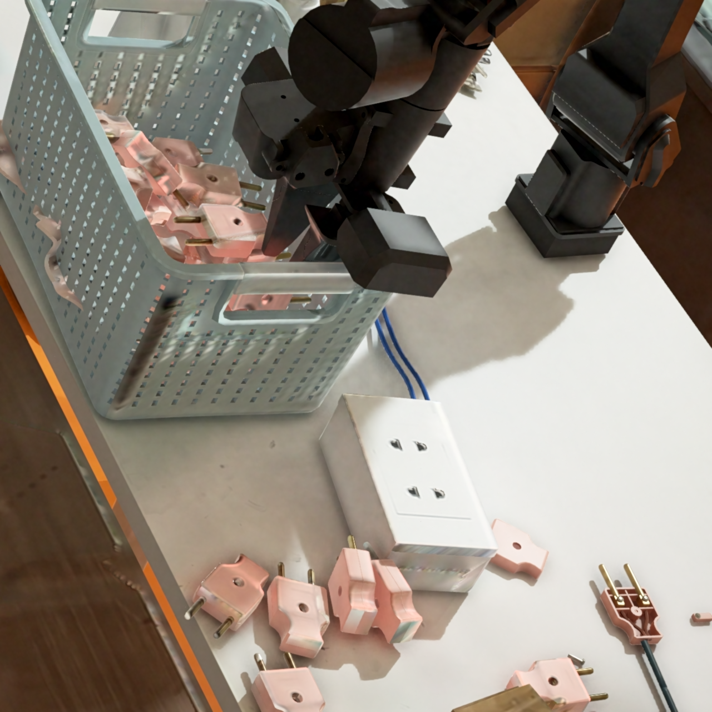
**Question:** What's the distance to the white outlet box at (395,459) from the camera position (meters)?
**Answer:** 1.44

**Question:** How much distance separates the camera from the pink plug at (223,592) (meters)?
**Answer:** 1.35

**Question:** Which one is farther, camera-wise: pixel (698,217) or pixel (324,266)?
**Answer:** pixel (698,217)

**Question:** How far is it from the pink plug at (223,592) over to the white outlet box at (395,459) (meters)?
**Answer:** 0.15

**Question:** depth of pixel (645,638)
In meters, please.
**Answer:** 1.47

